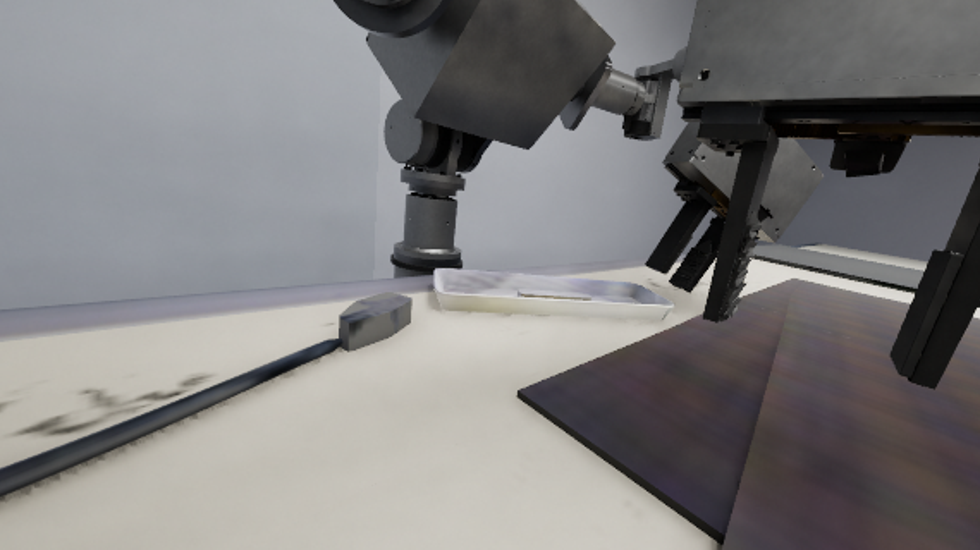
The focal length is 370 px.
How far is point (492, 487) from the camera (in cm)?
13.4
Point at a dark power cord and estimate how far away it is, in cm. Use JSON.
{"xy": [380, 318], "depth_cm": 22.7}
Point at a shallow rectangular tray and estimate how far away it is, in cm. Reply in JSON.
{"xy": [487, 291], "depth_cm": 36.0}
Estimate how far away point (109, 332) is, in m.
0.197
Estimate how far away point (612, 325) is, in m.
0.323
